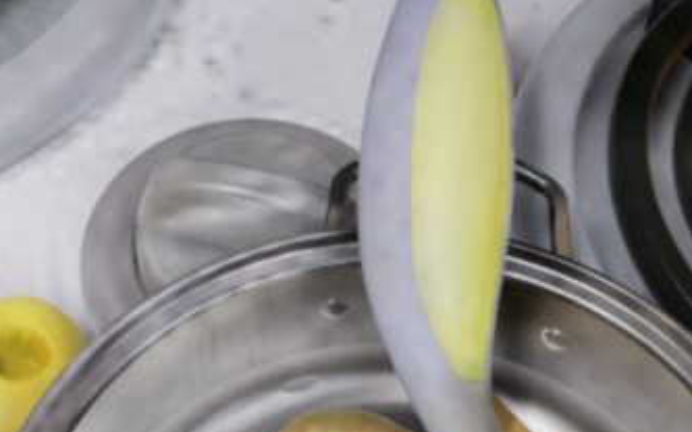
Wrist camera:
3D dist the point at (144,92) to the point at (483,385):
10 centimetres
the point at (181,329) ↔ the point at (385,181) distance:
3 centimetres
camera range to the point at (181,329):
19 centimetres
the point at (3,198) z-depth:
23 centimetres
camera-nearest of the point at (508,13) and the point at (483,385):
the point at (483,385)
the point at (385,181) z-depth:
19 centimetres
the point at (412,140) depth:
19 centimetres
depth at the point at (144,92):
24 centimetres
